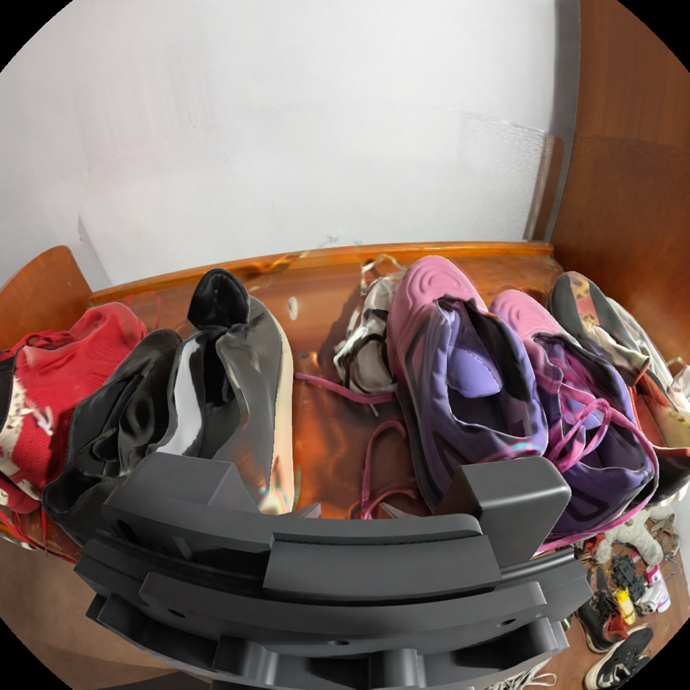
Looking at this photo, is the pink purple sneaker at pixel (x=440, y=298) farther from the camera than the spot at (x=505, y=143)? No.
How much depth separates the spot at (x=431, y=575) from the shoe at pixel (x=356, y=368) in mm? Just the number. 293
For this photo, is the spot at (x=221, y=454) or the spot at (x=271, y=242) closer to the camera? spot at (x=221, y=454)
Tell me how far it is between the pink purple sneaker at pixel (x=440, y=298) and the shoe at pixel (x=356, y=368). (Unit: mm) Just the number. 113
